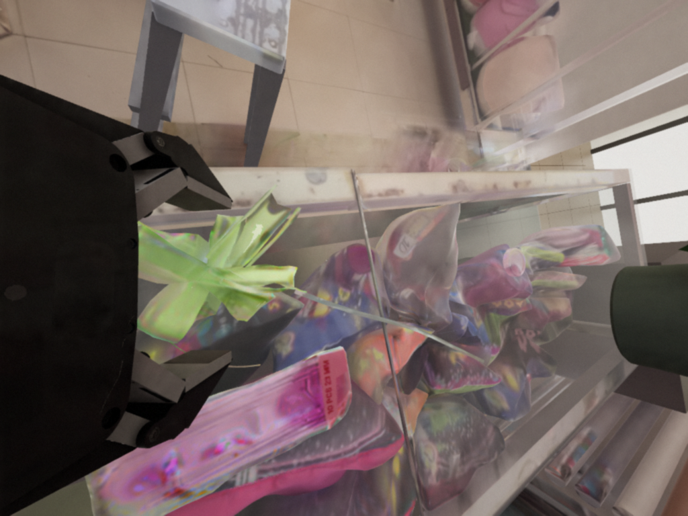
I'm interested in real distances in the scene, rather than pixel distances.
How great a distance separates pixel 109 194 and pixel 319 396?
19.3 centimetres

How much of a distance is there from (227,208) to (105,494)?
0.183 m

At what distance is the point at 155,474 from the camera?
0.148 metres

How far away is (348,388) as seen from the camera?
20.6cm

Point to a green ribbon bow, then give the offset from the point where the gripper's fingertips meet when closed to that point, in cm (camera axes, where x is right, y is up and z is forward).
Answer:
(222,265), offset (0.3, 0.9, -0.7)

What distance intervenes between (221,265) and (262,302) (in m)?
0.038

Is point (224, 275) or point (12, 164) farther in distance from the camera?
point (224, 275)

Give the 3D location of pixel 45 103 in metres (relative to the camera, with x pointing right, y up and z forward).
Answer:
(-0.082, 0.042, 0.065)

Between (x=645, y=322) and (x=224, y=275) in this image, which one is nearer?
(x=224, y=275)

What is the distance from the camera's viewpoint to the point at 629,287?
46.9 cm

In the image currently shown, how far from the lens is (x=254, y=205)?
6.63 inches

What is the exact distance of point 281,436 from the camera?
180 mm

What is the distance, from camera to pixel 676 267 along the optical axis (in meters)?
0.447

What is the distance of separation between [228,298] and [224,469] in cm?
12.2

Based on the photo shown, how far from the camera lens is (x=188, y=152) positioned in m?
0.111

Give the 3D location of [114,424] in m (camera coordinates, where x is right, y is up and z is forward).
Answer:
(-0.060, -0.044, 0.062)

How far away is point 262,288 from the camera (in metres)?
0.157

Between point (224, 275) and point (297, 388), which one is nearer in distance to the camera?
point (224, 275)
